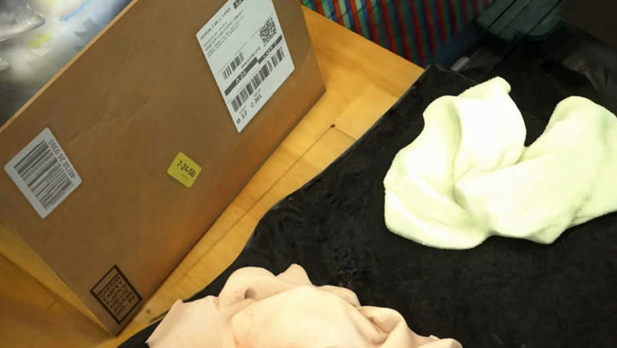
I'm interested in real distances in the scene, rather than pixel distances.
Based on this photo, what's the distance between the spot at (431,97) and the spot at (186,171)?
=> ~30.7 cm
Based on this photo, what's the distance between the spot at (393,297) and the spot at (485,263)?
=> ~10.0 cm
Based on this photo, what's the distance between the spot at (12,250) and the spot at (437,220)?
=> ~44.7 cm
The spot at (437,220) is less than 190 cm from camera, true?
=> yes
